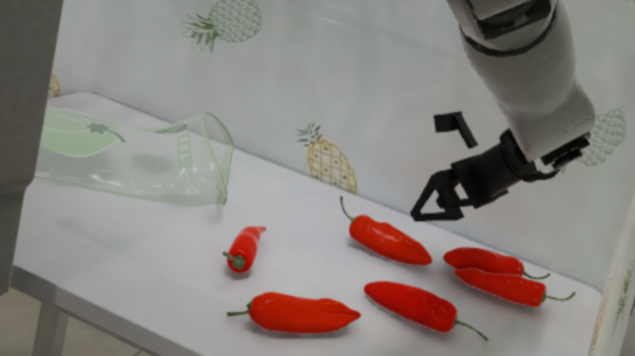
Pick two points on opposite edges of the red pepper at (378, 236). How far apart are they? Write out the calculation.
Real size ~ 13.1 cm
Endpoints: (349, 219), (427, 265)
Apparent size = sqrt((427 - 349)**2 + (265 - 219)**2) = 91 px
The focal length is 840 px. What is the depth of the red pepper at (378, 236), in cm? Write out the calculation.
Distance = focal length * real size / apparent size = 840 * 13.1 / 91 = 120.9 cm
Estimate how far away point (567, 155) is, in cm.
103.6
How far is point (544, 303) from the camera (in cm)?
120.7
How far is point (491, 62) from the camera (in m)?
0.787
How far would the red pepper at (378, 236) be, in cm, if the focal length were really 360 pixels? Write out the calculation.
Distance = focal length * real size / apparent size = 360 * 13.1 / 91 = 51.8 cm
